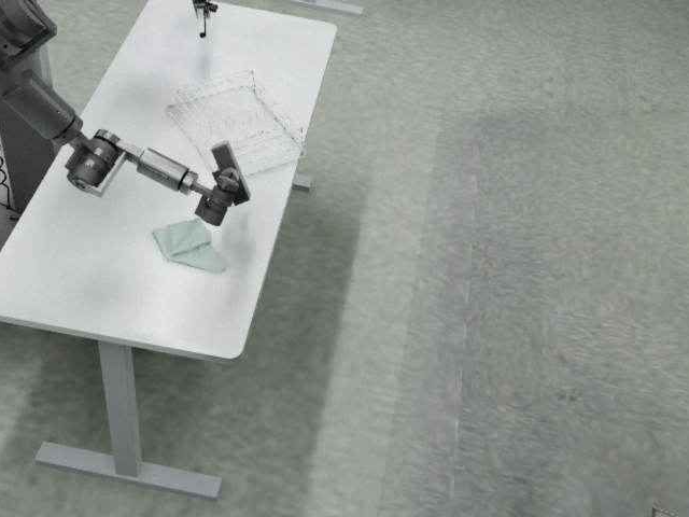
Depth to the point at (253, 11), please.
3.40 metres
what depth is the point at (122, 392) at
2.52 metres
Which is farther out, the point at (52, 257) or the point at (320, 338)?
the point at (320, 338)
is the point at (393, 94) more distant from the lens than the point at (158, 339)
yes
